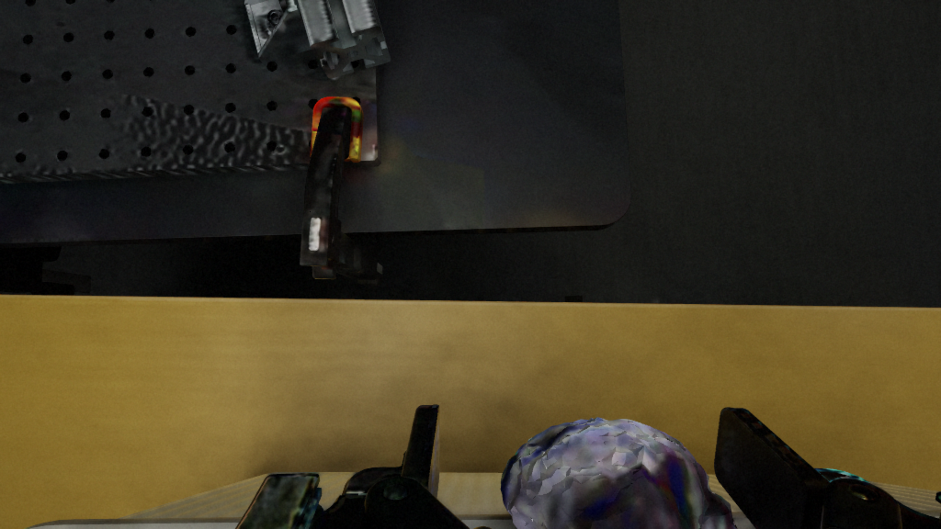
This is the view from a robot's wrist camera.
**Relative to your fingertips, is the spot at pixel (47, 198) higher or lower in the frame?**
higher

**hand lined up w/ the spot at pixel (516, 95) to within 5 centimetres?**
no

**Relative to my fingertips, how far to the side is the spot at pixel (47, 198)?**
29.0 centimetres to the left

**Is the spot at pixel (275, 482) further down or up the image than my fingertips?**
down

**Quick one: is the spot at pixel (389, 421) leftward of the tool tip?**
yes

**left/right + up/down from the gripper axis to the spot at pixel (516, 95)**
0.3 centimetres to the right; 11.3 centimetres up

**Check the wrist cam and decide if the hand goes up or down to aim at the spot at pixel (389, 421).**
down

